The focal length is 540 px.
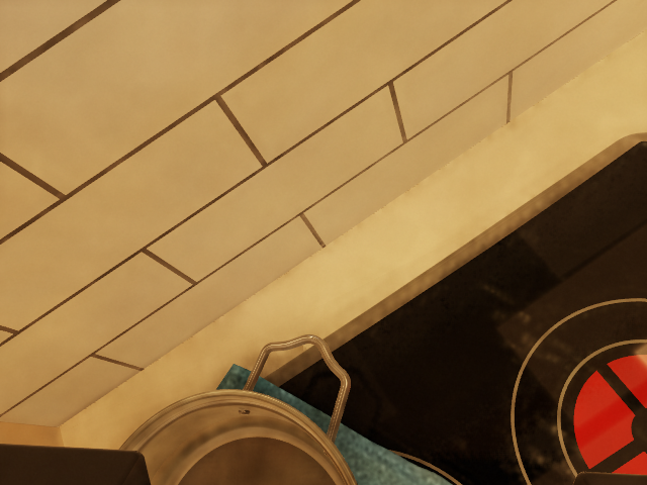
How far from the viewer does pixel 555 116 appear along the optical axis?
0.770ft

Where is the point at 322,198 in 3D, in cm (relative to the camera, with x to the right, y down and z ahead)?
(0.0, -1.7, 21.0)

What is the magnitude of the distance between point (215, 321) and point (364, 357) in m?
0.071

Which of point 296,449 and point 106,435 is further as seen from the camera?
point 106,435

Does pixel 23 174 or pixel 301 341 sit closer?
pixel 23 174

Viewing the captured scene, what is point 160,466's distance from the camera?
0.663 feet

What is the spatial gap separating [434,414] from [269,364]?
71 millimetres

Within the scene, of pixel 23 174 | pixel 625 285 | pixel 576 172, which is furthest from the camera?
pixel 576 172

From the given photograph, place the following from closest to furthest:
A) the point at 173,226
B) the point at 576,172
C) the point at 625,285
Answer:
the point at 173,226, the point at 625,285, the point at 576,172

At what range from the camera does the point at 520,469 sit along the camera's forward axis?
18.4 cm

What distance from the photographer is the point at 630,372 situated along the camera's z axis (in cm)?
18.6

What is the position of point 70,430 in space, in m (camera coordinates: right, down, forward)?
(-0.113, 0.084, 0.241)

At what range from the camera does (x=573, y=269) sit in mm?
204

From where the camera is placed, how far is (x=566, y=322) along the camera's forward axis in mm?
198

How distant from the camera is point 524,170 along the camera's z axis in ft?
0.752

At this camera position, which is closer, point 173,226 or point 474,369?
point 173,226

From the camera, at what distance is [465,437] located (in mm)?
193

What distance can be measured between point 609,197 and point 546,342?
6.3 centimetres

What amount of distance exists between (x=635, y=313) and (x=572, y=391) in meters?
0.036

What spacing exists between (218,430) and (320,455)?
4.1cm

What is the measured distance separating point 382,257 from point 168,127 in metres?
0.116

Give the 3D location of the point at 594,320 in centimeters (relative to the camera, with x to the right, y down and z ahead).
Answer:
(9.8, 2.8, 19.6)

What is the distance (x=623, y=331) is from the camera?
0.192 m
